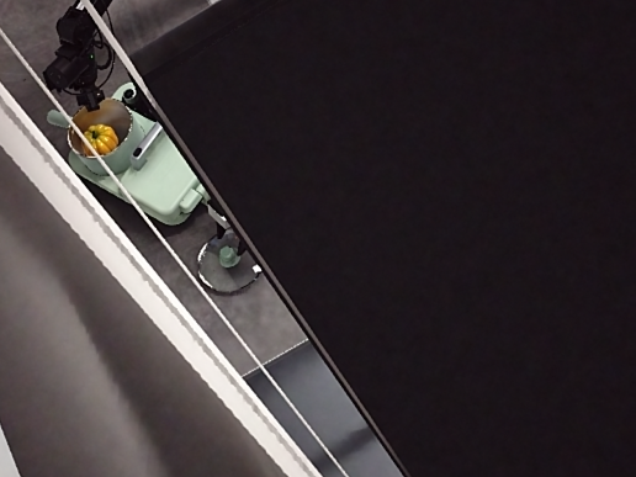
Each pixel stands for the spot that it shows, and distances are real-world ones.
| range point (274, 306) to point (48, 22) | 105 centimeters |
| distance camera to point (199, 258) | 373 centimeters |
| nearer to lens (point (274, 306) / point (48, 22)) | point (274, 306) |
